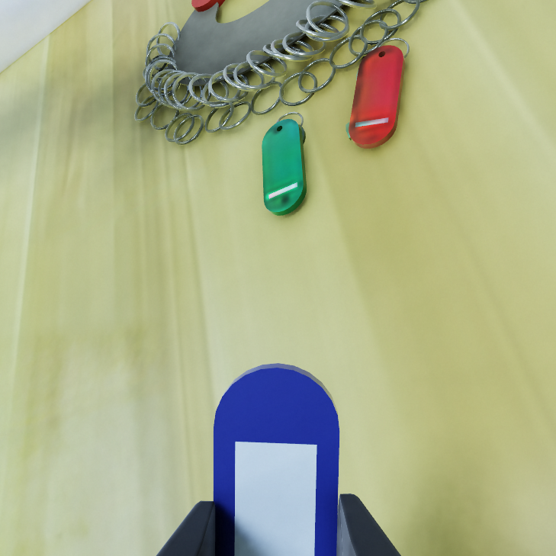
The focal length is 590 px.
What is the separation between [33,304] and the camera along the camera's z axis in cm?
36.9

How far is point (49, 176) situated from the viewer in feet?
1.415

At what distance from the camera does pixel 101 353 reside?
31.4 cm

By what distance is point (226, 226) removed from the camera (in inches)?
11.96

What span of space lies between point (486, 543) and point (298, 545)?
0.099m

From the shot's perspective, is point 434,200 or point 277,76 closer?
point 434,200

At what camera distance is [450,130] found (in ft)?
0.832

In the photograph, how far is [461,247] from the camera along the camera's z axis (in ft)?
0.743

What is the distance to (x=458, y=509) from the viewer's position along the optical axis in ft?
0.613

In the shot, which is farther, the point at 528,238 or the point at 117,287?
the point at 117,287

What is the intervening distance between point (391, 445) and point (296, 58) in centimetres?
21.1

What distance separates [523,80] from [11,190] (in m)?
0.373

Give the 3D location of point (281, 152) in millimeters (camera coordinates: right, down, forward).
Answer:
(2, -63, 298)

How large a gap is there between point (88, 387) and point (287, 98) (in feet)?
0.617

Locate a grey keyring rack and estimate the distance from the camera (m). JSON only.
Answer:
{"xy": [191, 62], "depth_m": 0.383}

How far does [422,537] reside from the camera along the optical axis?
189mm

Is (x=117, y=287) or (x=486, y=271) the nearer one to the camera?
(x=486, y=271)

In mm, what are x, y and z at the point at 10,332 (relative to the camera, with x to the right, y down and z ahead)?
(-169, 35, 370)
